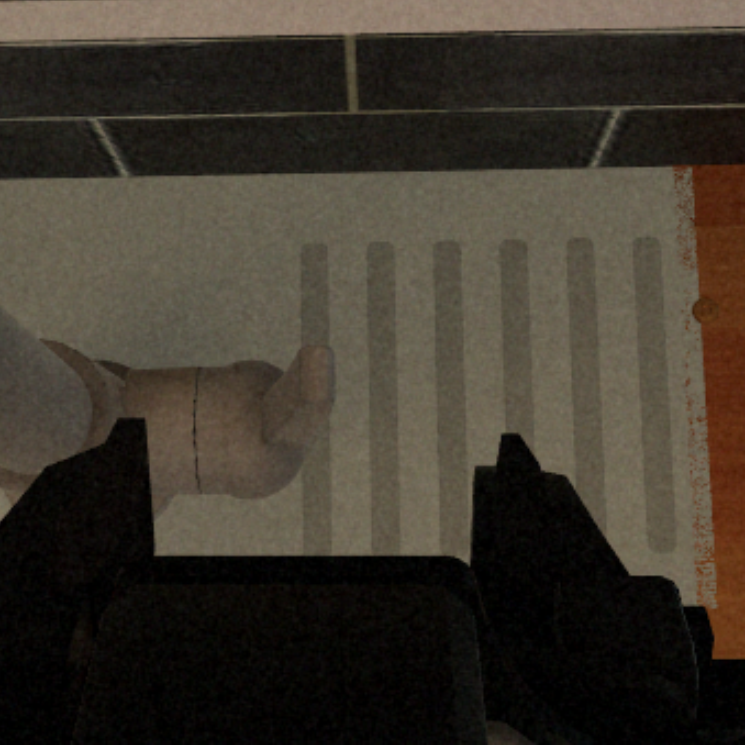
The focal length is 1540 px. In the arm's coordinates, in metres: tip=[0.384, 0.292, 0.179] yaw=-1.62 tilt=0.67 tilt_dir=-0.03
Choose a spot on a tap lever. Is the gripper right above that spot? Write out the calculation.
Tap lever: pixel (251, 431)
Going straight down, the gripper lands at: (347, 572)
Gap right in the image ≈ -0.020 m
Gap up in the image ≈ 0.029 m
Image right, in the arm's axes = (cos(yaw), sin(yaw)) = (cos(-1.62), sin(-1.62)) = (-0.049, -0.999)
Image up, in the arm's axes = (-sin(yaw), cos(yaw)) = (0.999, -0.049)
Move = gap right × image right + gap up × image up = -0.020 × (-0.049, -0.999) + 0.029 × (0.999, -0.049) = (0.030, 0.019) m
Goal = tip + move = (0.384, 0.292) + (0.030, 0.019) = (0.414, 0.311) m
Distance to move = √(0.030² + 0.019²) = 0.036 m
Lined up (within 0.02 m)? 0.036 ≥ 0.02, so no
